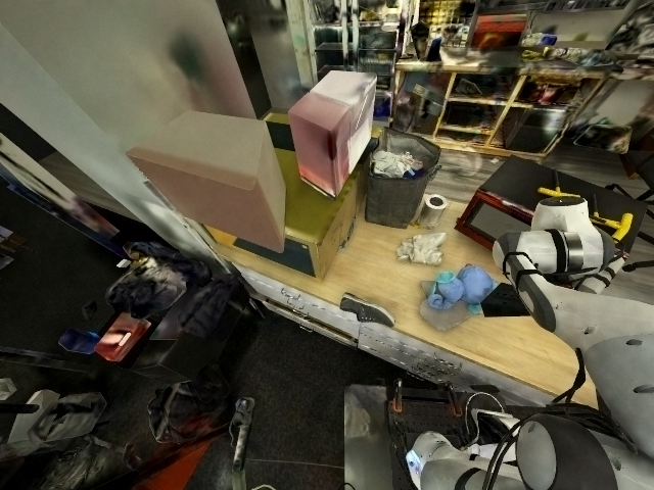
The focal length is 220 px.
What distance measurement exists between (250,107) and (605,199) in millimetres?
1627

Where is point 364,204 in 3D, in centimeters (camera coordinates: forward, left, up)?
(131.6, -22.1, 24.0)

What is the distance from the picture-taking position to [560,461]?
0.760 ft

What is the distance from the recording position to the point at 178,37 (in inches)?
32.32

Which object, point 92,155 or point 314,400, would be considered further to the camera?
point 314,400

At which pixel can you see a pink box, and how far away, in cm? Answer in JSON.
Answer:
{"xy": [317, 147], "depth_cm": 74.7}

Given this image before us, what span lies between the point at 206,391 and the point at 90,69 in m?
1.585

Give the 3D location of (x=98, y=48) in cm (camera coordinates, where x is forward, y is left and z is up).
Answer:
(64.9, 66.8, 57.6)

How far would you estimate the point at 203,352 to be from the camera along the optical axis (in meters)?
1.427

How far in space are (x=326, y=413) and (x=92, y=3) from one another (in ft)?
6.849

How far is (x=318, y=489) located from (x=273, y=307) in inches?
42.20

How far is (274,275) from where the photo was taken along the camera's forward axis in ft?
3.627

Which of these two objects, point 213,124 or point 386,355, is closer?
point 213,124

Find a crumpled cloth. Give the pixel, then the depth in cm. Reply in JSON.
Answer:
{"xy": [389, 167], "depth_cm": 103.5}

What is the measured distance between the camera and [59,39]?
0.582 metres

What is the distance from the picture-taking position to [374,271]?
1.066 meters

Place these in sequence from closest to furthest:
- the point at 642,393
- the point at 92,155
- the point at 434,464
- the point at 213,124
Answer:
the point at 642,393 < the point at 434,464 < the point at 213,124 < the point at 92,155

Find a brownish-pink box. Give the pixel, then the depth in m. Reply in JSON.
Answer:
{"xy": [243, 170], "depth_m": 0.581}

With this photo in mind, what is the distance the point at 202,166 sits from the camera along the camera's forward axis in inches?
23.97

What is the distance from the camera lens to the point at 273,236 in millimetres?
700
